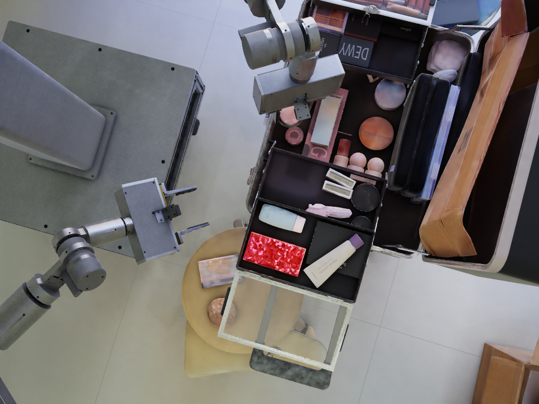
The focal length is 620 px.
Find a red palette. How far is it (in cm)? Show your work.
Position in the image: (267, 254)
Opposite edges: (246, 245), (302, 262)
Apparent size = sqrt((302 - 246)**2 + (262 - 245)**2) = 59 px
Physical size ~ 12.2 cm
Distance from the camera = focal length * physical size / apparent size = 620 * 12.2 / 59 = 128.2 cm
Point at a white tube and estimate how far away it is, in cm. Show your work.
Position in the image: (318, 272)
Opposite edges: (310, 279), (353, 246)
Apparent size = sqrt((353 - 310)**2 + (279 - 246)**2) = 54 px
Physical size ~ 11.5 cm
Distance from the camera = focal length * physical size / apparent size = 620 * 11.5 / 54 = 132.0 cm
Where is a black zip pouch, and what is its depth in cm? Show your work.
Position in the image: (411, 170)
Opposite edges: (401, 194), (433, 75)
Apparent size = sqrt((433 - 401)**2 + (194 - 75)**2) = 123 px
Physical size ~ 26.8 cm
Distance from the camera = focal length * physical size / apparent size = 620 * 26.8 / 123 = 135.1 cm
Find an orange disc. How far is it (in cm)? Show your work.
Position in the image: (375, 135)
Opposite edges: (358, 133), (393, 133)
Apparent size = 393 - 358 = 35 px
Physical size ~ 8.1 cm
Distance from the camera = focal length * physical size / apparent size = 620 * 8.1 / 35 = 143.5 cm
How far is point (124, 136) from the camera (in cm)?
160.4
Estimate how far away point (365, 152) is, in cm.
146.7
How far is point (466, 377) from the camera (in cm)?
193.2
